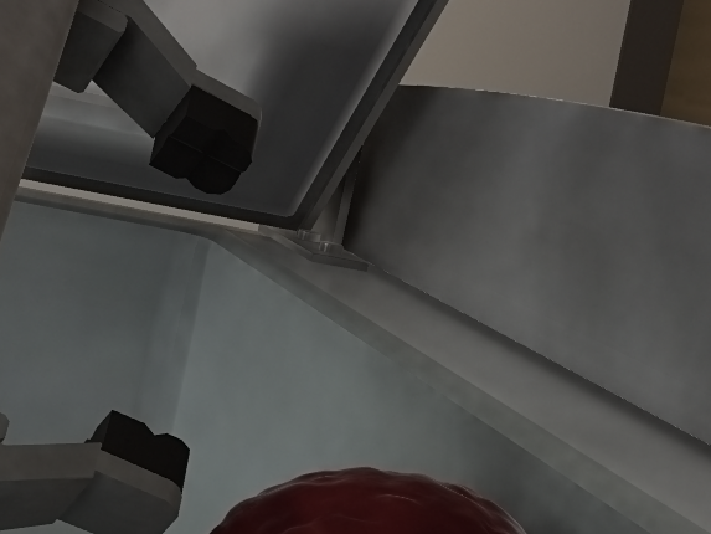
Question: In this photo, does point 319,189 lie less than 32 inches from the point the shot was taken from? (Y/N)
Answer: Y

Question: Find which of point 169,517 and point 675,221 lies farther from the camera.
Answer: Point 675,221 is more distant.

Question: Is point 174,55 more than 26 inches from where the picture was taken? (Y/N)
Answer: N

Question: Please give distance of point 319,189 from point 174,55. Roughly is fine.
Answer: Roughly 10 inches.

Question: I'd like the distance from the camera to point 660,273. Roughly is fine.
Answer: Around 17 inches.

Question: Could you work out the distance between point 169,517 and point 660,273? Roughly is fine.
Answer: About 6 inches apart.

